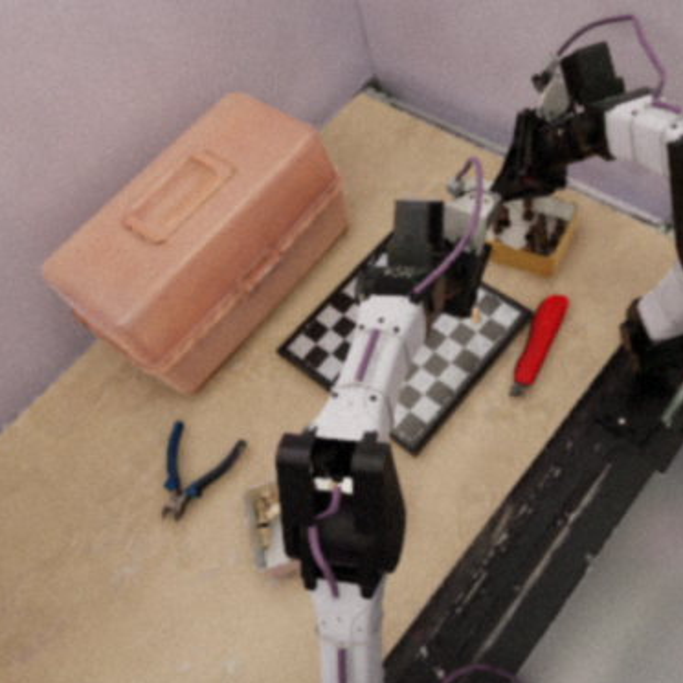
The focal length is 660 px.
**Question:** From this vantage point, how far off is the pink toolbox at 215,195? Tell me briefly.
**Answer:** Seen from the camera, the pink toolbox at 215,195 lies at a depth of 92.0cm.

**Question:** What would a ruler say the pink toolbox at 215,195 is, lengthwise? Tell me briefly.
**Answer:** At full length, the pink toolbox at 215,195 measures close to 41.9cm.

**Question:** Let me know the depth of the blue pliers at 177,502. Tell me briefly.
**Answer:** The z-distance from the camera to the blue pliers at 177,502 is 93.5cm.

